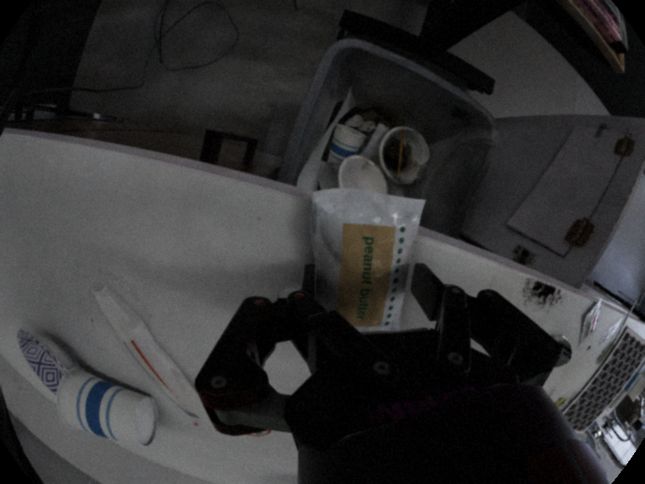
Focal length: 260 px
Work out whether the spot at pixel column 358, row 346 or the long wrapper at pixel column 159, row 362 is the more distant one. I think the long wrapper at pixel column 159, row 362.
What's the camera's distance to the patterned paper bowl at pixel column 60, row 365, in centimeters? Its depth is about 16.7 cm.
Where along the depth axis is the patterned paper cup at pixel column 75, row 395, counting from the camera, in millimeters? Maybe 158 mm.
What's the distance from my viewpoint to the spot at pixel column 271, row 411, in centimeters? 6.7 cm or so.
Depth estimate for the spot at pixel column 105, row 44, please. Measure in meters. Its depth is about 0.696 m.
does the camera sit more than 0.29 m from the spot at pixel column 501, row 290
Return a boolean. false
